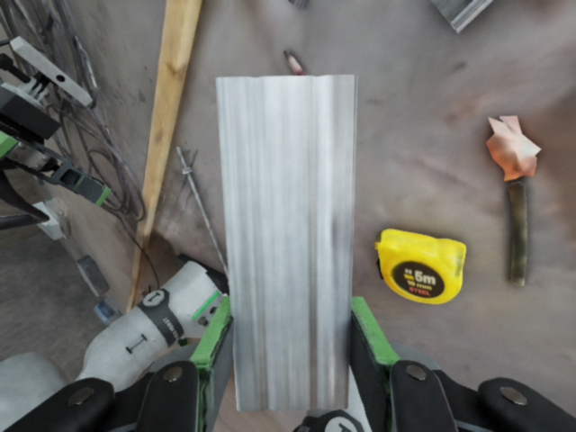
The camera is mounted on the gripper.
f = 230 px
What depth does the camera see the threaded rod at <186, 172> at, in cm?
The camera is 40.3 cm from the threaded rod at <186, 172>.
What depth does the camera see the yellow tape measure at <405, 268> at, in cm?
The camera is 22.5 cm from the yellow tape measure at <405, 268>.
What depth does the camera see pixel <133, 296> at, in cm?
The camera is 124.5 cm from pixel <133, 296>.
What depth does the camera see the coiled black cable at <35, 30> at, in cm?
The camera is 46.7 cm from the coiled black cable at <35, 30>.
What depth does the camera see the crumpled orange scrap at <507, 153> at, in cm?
The camera is 16.4 cm from the crumpled orange scrap at <507, 153>.
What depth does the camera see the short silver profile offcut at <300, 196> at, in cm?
The camera is 8.1 cm from the short silver profile offcut at <300, 196>.
